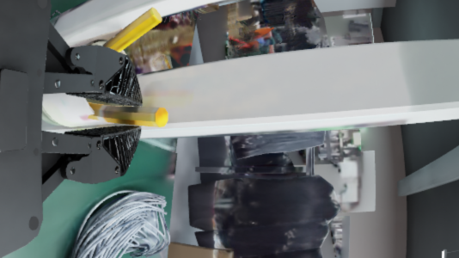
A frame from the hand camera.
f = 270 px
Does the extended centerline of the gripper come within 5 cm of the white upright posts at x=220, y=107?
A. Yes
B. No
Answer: B. No
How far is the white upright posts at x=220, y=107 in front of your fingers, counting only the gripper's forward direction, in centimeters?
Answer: 2.6 cm
